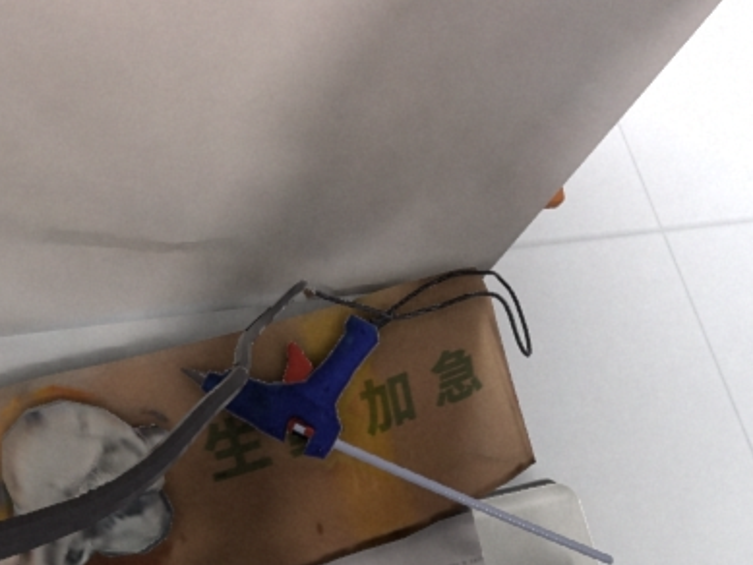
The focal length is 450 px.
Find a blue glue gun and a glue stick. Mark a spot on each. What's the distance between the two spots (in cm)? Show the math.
Blue glue gun: pixel (293, 393), depth: about 32.4 cm
Glue stick: pixel (515, 523), depth: about 34.0 cm
Offset in the image plane: about 19.5 cm
Depth offset = 34.0 - 32.4 = 1.6 cm
Total distance = sqrt(offset in the image plane^2 + depth offset^2) = sqrt(19.5^2 + 1.6^2) = 19.6 cm
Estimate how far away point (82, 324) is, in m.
0.356
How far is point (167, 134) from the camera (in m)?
0.189
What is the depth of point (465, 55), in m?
0.179
